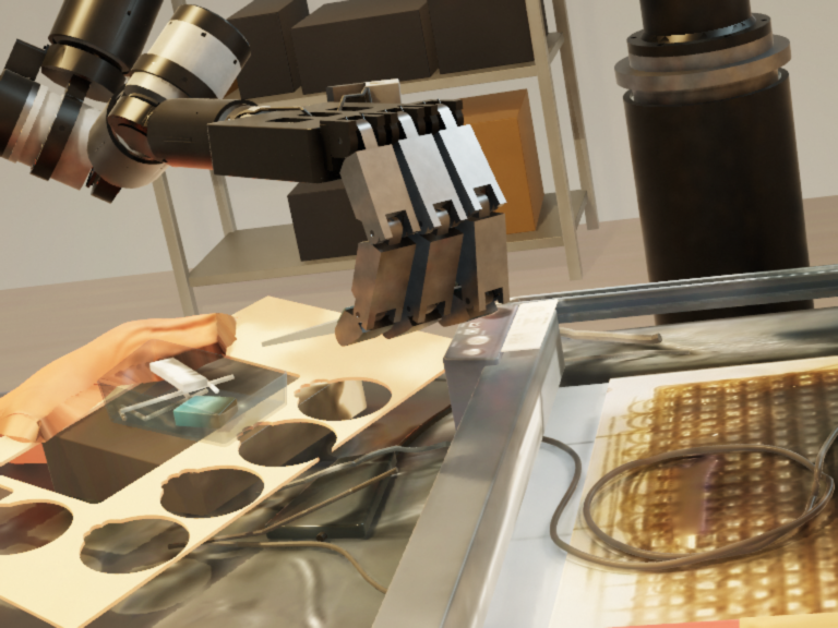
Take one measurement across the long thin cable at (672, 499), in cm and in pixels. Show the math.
True size ≈ 17.8 cm
Edges: (557, 504), (832, 493)
Apparent size = √((832 − 557)² + (504 − 493)²) = 275 px
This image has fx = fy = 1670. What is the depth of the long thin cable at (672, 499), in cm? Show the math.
Distance = focal length × true size ÷ apparent size = 1670 × 17.8 ÷ 275 = 108.1 cm
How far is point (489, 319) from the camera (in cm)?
129.8
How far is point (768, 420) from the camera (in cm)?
117.3
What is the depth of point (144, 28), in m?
1.51
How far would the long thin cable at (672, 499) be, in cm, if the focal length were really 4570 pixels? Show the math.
Distance = focal length × true size ÷ apparent size = 4570 × 17.8 ÷ 275 = 295.8 cm
